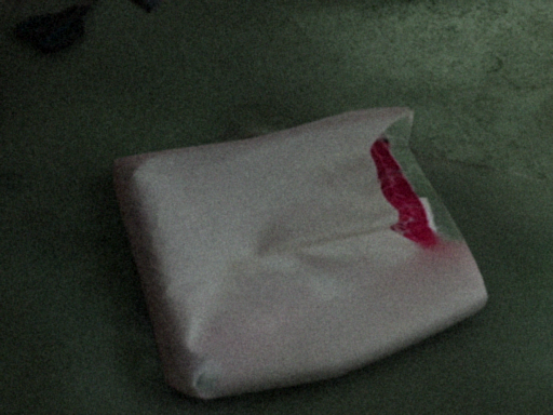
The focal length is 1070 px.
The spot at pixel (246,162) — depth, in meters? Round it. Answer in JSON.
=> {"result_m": 1.20}
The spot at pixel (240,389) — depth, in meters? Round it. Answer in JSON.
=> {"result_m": 1.00}
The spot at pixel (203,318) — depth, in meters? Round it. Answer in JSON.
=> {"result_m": 1.03}
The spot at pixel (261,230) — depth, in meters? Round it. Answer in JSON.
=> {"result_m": 1.11}
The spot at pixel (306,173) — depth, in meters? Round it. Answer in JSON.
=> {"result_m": 1.18}
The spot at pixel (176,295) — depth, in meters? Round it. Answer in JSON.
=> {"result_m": 1.06}
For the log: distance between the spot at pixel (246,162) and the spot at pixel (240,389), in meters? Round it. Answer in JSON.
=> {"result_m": 0.30}
